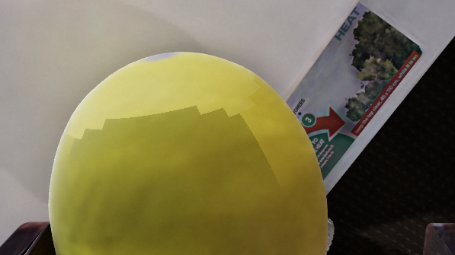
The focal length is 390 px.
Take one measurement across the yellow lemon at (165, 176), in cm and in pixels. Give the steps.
Physical size ≈ 5.6 cm
Edge pixels: (51, 176), (322, 176)
Size in the image = 322 - 51 = 271 px
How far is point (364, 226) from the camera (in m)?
1.052
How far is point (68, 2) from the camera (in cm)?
11.3
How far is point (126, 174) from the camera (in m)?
0.070
